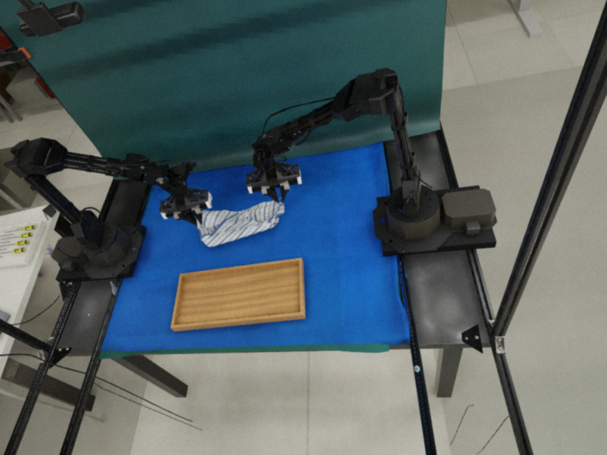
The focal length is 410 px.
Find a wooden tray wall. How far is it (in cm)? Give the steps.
Position in the image: (228, 270)
Edge pixels: (179, 276), (302, 260)
Size in pixels = √((302 − 179)² + (276 − 260)²) = 124 px
Real size ≈ 36.9 cm
Distance from the camera = focal length × real size / size in pixels = 410 × 36.9 / 124 = 122.0 cm
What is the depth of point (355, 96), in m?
0.804
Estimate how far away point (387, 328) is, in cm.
98.7
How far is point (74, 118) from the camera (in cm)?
142.0
